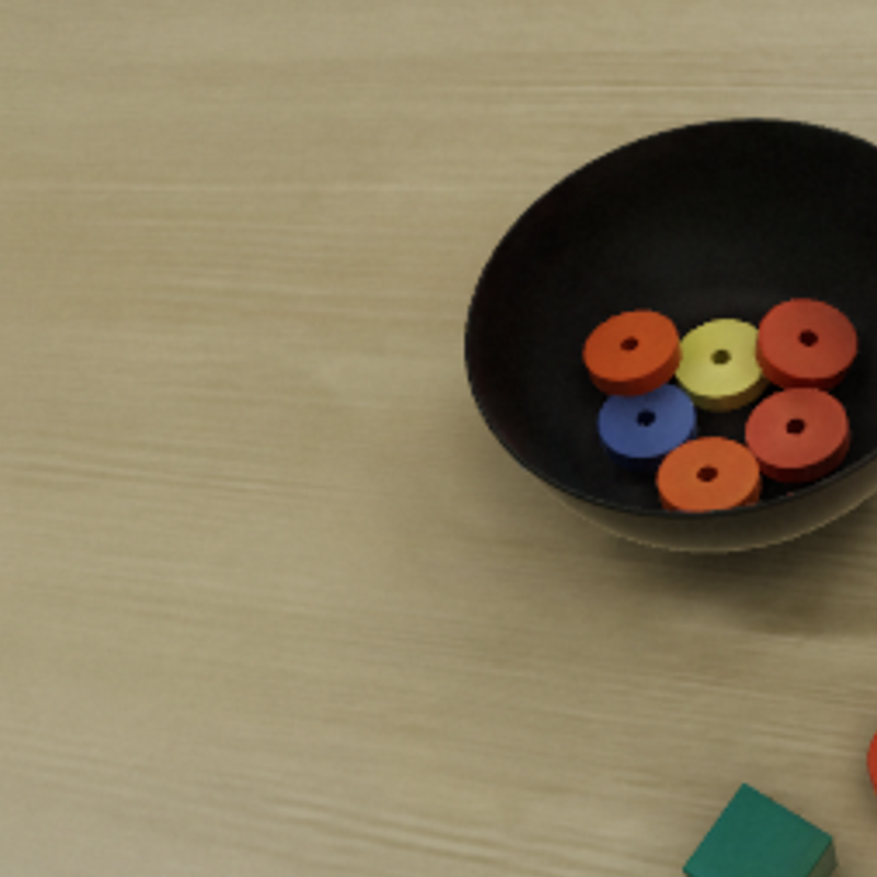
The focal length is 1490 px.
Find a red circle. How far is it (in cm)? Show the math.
Location: (785, 355)
Edges: (755, 344), (856, 344)
Apparent size = 856 - 755 = 101 px
Physical size ≈ 3.6 cm
Depth = focal length · physical size / apparent size = 1490 · 3.6 / 101 = 53.1 cm
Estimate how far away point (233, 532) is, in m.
0.604
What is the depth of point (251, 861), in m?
0.526
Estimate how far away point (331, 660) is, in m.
0.559
